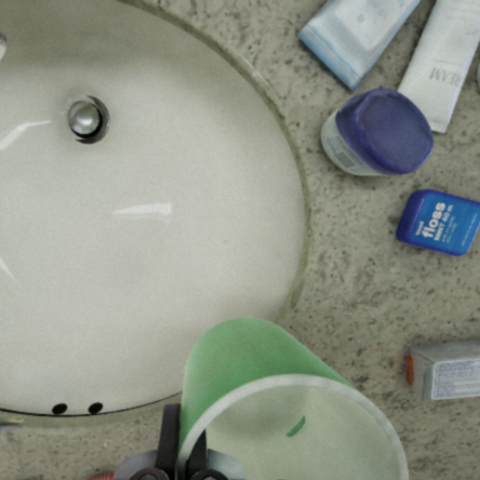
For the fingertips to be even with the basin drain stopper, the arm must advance 0.245m.
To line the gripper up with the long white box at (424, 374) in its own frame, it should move 0.180m right and 0.031m down.
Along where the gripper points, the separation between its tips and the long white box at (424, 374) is 0.109m.
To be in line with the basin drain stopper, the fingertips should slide 0.121m left.
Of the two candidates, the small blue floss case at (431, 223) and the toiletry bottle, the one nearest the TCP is the toiletry bottle.
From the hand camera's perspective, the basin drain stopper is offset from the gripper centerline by 0.200m up.
